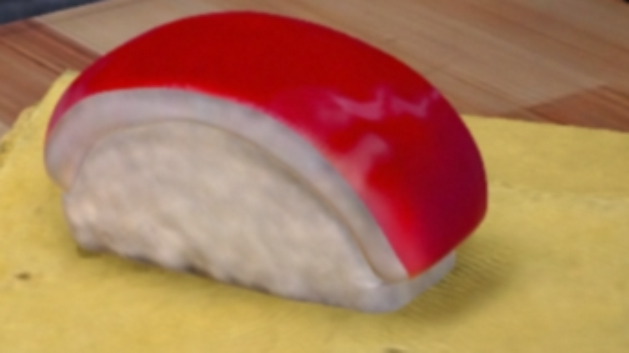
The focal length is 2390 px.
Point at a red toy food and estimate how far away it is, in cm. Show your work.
Pixel: (208, 121)
Endpoints: (56, 102), (487, 206)
Span in the image = sqrt((487 - 56)**2 + (206 - 102)**2) = 443 px
Physical span ~ 5.9 cm
Distance from the camera = focal length * physical span / span in the image = 2390 * 5.9 / 443 = 31.8 cm
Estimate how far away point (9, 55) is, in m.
0.428
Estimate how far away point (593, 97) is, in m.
0.399
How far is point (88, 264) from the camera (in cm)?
32.8
